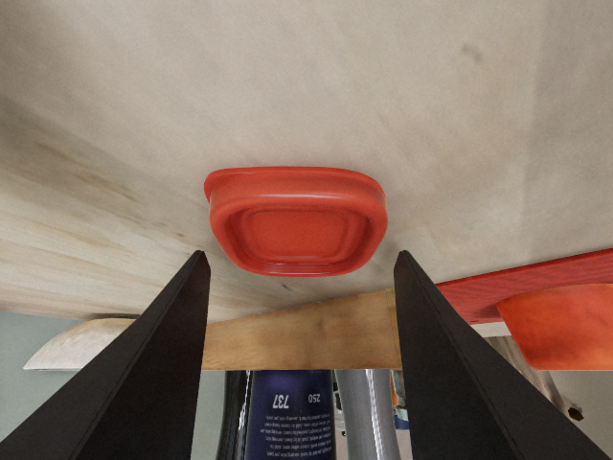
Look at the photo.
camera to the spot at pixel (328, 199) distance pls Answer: It's about 0.066 meters away.
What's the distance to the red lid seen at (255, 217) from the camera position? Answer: The camera is 0.084 meters from the red lid seen at (255, 217).
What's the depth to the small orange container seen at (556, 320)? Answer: Somewhere near 0.152 meters.
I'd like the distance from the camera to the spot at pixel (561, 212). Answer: It's roughly 0.090 meters from the lens.
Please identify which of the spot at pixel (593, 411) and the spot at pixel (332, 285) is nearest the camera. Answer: The spot at pixel (332, 285) is closest.
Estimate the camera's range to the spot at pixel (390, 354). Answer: I'd say 0.150 meters.
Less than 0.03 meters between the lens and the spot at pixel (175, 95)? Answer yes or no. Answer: no
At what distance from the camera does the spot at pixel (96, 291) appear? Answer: Somewhere near 0.181 meters.
